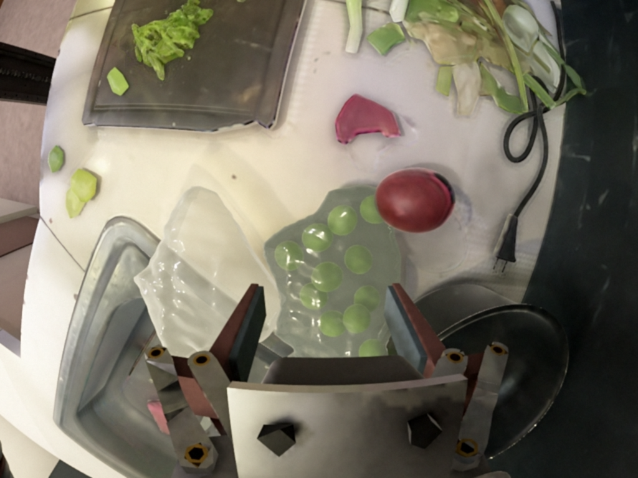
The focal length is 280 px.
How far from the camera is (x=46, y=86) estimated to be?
0.45 metres

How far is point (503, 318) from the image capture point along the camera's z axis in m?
0.28

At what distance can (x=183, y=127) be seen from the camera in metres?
0.21

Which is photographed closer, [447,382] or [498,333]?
[447,382]

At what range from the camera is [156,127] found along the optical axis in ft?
0.68

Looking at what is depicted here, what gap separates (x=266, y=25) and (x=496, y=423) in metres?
0.47

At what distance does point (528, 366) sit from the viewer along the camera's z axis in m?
0.23

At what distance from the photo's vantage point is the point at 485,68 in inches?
8.28

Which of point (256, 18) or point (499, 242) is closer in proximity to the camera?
point (256, 18)

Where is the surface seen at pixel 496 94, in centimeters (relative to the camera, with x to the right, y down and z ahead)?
(18.0, -14.6, 21.8)

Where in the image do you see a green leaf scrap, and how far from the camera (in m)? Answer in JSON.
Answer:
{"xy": [498, 91], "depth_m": 0.216}

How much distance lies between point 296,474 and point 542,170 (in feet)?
1.14

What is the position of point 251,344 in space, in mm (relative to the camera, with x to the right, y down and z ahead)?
(-30, 46, 115)

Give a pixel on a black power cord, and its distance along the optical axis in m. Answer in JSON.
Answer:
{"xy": [506, 246], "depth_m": 0.252}

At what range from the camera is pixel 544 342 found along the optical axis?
20.8cm

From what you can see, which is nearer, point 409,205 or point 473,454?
point 473,454

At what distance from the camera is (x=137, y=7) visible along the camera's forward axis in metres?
0.17

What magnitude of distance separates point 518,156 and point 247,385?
0.32 metres

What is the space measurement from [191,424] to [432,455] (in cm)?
6.1
